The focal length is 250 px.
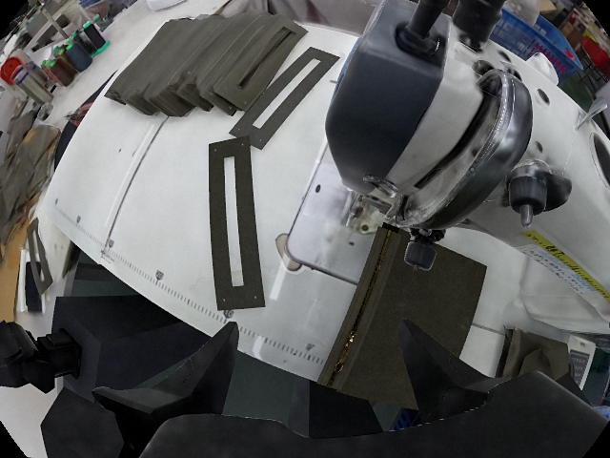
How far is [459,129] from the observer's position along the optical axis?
2.71 inches

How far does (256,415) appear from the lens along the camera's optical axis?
844mm

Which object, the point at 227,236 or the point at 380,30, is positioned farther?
the point at 227,236

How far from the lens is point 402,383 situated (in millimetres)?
229

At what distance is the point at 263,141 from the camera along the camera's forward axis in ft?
0.951

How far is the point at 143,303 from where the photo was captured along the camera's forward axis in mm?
476

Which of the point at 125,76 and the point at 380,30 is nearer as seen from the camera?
the point at 380,30

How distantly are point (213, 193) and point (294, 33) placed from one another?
30.0cm

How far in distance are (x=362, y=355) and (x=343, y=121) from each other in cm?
23.6

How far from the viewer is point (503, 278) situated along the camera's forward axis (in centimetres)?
25.0

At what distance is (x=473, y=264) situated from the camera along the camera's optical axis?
0.253 m

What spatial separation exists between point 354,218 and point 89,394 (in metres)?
0.493

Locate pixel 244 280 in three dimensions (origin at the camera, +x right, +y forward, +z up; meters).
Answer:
(-0.065, 0.258, -0.055)

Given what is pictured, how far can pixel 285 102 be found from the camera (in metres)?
0.302

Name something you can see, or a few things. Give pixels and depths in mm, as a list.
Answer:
- thread cone [97,38]: 423 mm
- white sewing machine plate [335,199]: 274 mm
- fabric strip [32,230]: 326 mm
- olive slotted strip [229,301]: 254 mm

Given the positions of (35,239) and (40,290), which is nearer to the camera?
(40,290)

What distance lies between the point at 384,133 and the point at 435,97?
1.00 inches

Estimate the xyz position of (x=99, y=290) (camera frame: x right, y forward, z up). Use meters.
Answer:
(-1.082, 0.963, -0.324)
